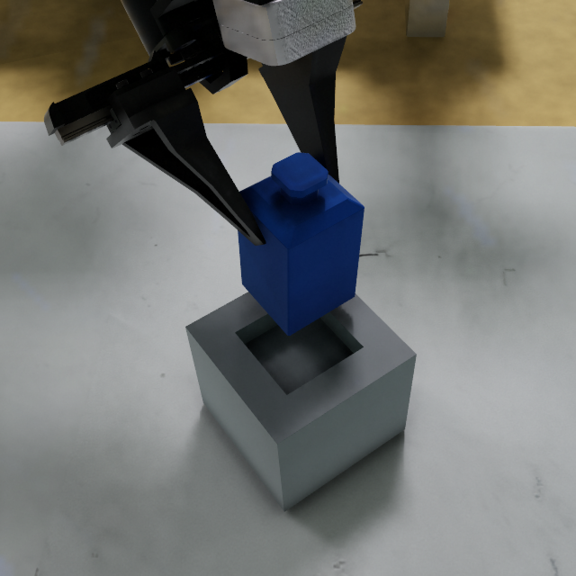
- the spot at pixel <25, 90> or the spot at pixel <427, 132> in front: the spot at pixel <427, 132>
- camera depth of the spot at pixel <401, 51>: 0.77 m
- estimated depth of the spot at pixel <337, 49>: 0.36 m
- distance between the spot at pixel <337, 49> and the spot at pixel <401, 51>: 0.44 m
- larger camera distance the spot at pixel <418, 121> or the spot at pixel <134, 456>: the spot at pixel <418, 121>
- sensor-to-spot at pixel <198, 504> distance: 0.44 m
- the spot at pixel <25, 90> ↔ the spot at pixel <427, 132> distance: 0.40 m
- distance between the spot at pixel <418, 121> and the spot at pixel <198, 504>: 0.42 m
